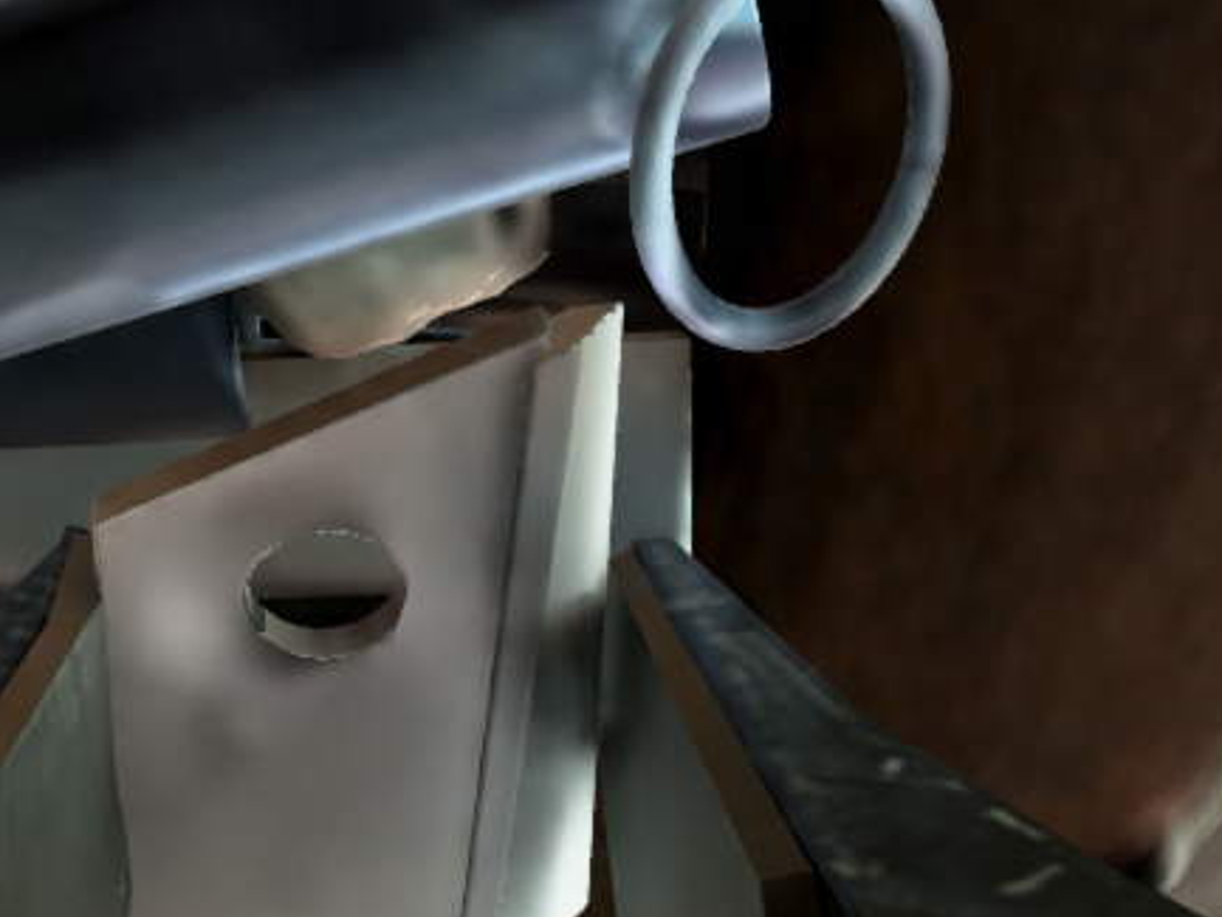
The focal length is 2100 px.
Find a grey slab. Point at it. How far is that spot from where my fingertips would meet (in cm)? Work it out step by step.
Where the fingertips would meet: at (359, 525), depth ≈ 14.2 cm
Grey slab: at (300, 836), depth ≈ 14.0 cm
Ahead = object depth - fingertip depth = 14.0 - 14.2 = -0.2 cm
Right of the fingertips ≈ -0.4 cm
Down from the fingertips ≈ 2.1 cm
Straight-line distance = √(ahead² + right² + down²) = √((-0.2)² + (-0.4)² + 2.1²) = 2.1 cm
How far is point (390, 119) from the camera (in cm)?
18.5
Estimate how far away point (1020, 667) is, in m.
0.22
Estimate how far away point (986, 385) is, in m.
0.24
